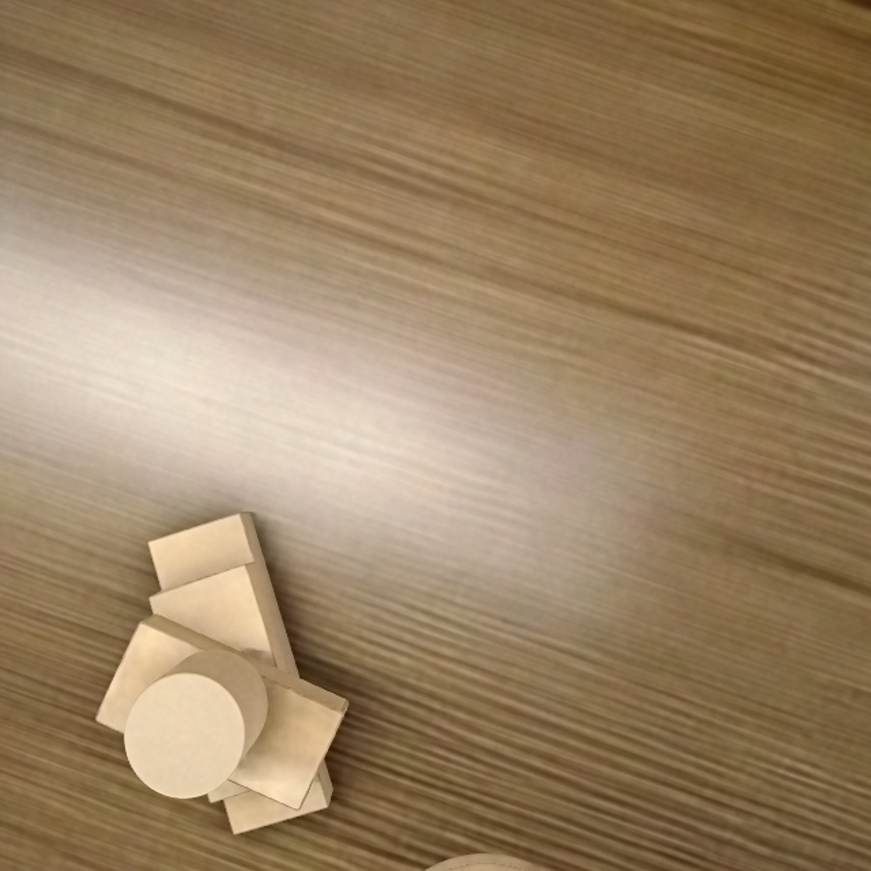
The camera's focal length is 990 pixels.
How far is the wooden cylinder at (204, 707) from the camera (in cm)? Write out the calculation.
Actual size ~ 4.0 cm
Opposite edges: (147, 785), (243, 657)
Size in the image = sqrt((243 - 147)**2 + (785 - 657)**2) = 160 px
Depth = focal length * actual size / size in the image = 990 * 4.0 / 160 = 24.8 cm
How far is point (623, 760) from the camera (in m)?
0.308
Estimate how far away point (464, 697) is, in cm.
30.9
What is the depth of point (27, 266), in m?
0.314
